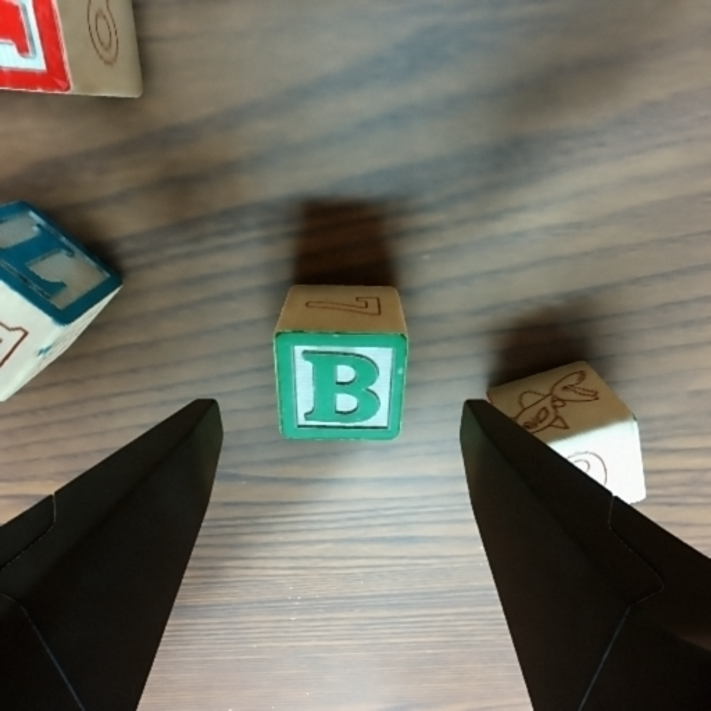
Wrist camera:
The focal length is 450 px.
Camera distance of the block @ (329, 374) in cm? Roughly is fine.
About 10 cm
Pixel (172, 445) and pixel (365, 420): how much farther off is the second one in cm? Roughly is fine.
About 4 cm
How long would a straight line from the block @ (329, 374) to pixel (511, 302) be in cm? Roughly is fine.
About 6 cm
How much distance separates the camera from pixel (218, 688) in cm? Roughly is fine.
About 23 cm
Am I right that pixel (446, 347) is closer to the camera than pixel (377, 524), or not? Return a boolean.
True
how about pixel (511, 302), is it farther than 9 cm from the camera
Return a boolean.
True
Range to pixel (52, 52) in cm? Roughly is fine.
About 7 cm
